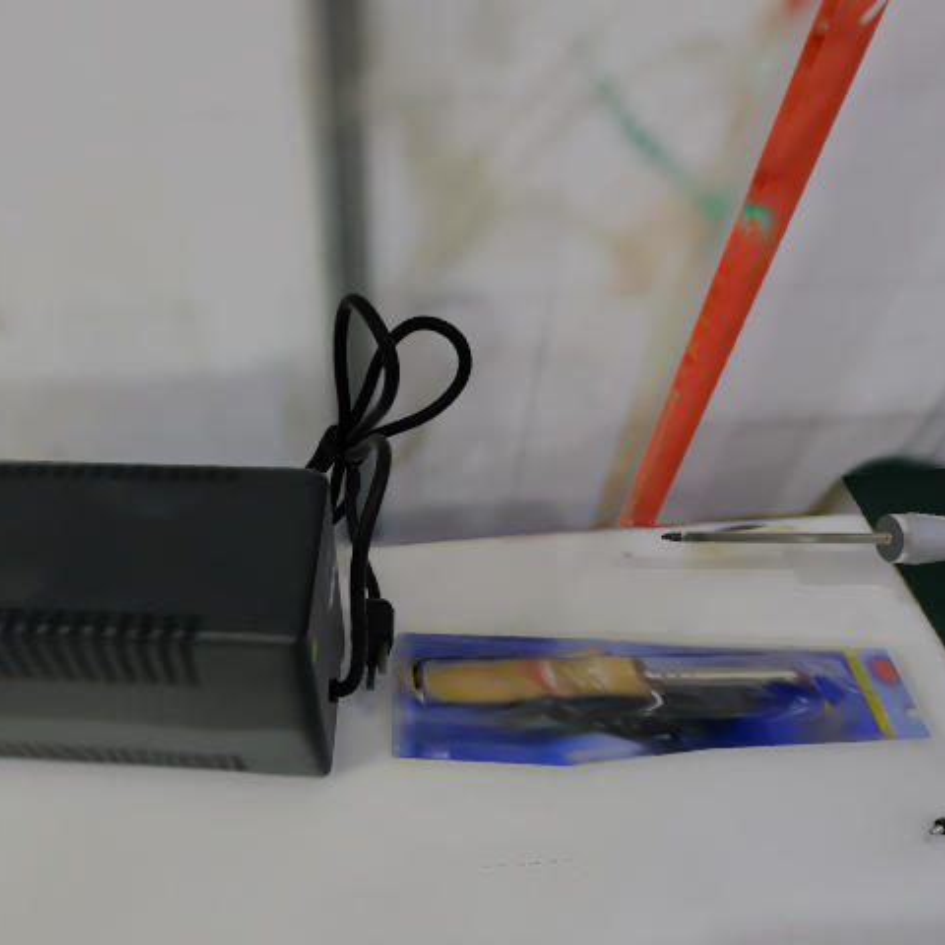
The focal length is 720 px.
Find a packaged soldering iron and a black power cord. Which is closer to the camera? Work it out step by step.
Packaged soldering iron: at (758, 695), depth: about 38.3 cm
Black power cord: at (375, 499), depth: about 32.6 cm
Compare the depths: 32.6 < 38.3
Closer: black power cord
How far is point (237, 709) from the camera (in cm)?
32.3
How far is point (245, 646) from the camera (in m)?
0.28
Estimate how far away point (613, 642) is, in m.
0.43
